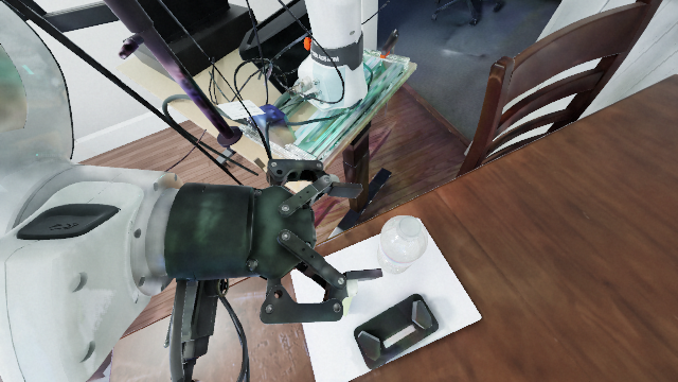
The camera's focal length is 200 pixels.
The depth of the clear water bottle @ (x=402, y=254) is 10.0 in.
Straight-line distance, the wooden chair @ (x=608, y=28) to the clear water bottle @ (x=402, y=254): 27.0 in.
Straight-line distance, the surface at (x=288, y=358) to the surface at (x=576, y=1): 51.1 in.
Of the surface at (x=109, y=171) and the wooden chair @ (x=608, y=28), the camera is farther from the wooden chair @ (x=608, y=28).
